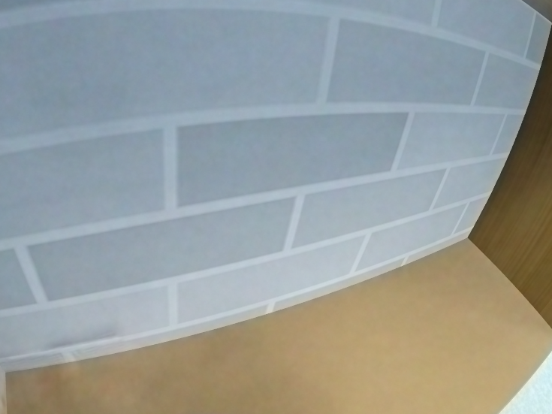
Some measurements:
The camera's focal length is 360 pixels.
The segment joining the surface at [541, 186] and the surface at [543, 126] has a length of 4 cm.
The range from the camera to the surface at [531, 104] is 22 cm.
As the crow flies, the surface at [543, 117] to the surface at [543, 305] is 14 cm.
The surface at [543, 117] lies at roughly 22 cm from the camera.
